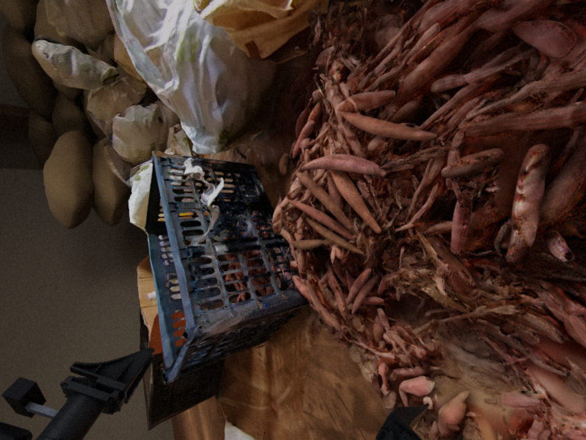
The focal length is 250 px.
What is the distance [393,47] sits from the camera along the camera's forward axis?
0.330 metres

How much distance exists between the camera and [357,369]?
1.647ft

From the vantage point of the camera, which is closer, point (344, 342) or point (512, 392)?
point (512, 392)

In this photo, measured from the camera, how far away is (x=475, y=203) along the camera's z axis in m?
0.272

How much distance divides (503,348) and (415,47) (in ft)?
1.225

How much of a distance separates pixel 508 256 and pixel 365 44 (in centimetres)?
35.0

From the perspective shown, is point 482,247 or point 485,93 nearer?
point 485,93

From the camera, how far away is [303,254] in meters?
0.517

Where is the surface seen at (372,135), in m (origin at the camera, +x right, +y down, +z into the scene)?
(0.106, -0.112, 0.324)

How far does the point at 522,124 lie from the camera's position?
0.212m

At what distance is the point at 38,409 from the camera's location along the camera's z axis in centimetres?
41.5

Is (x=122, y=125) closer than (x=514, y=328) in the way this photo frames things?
No

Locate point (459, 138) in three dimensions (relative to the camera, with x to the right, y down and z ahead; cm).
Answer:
(17.7, -8.6, 25.5)

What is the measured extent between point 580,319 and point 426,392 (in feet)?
0.743

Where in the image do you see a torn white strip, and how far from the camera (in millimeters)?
(205, 197), 571 millimeters

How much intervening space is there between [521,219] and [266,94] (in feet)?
2.008

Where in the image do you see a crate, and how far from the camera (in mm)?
[251,319], 488 mm

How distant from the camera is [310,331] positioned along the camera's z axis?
0.622 m

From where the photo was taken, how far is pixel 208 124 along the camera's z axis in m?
0.612

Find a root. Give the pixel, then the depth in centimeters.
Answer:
(458,407), 33.6 centimeters
